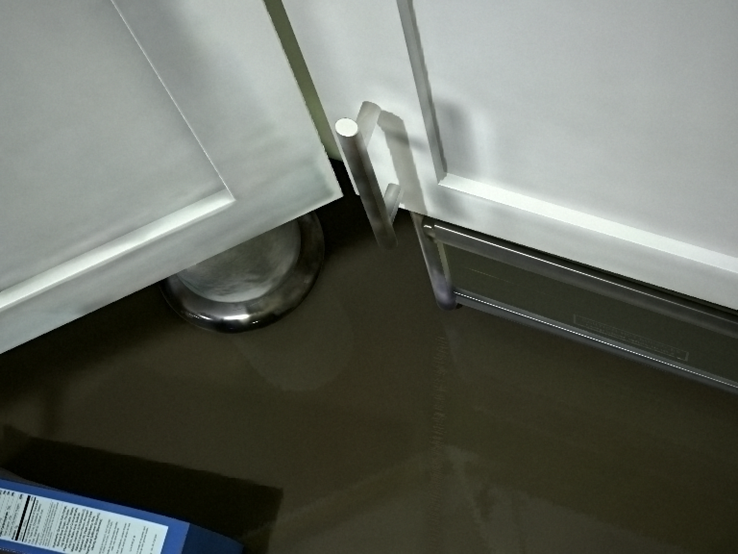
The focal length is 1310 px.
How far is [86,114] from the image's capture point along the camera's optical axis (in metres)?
0.618

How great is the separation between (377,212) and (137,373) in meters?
0.592

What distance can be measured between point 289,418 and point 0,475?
10.27 inches

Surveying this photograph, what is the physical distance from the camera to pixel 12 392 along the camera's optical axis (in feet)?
4.116

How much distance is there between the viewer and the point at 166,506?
1.197 m

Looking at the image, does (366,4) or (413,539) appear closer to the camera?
(366,4)

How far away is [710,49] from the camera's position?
50.0 cm

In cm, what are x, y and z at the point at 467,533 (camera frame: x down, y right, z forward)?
(22.6, 8.7, 115.1)

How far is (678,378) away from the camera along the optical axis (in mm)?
1170

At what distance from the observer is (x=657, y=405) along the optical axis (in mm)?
1164

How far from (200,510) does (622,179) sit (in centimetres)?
66.8

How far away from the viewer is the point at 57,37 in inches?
21.94

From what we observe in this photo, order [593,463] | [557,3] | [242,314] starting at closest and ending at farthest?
[557,3] < [593,463] < [242,314]

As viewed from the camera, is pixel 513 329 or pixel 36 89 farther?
pixel 513 329

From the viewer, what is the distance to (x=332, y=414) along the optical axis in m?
1.203

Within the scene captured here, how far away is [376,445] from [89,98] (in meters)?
0.642

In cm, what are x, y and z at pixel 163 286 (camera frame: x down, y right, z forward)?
(0.9, -19.7, 125.5)
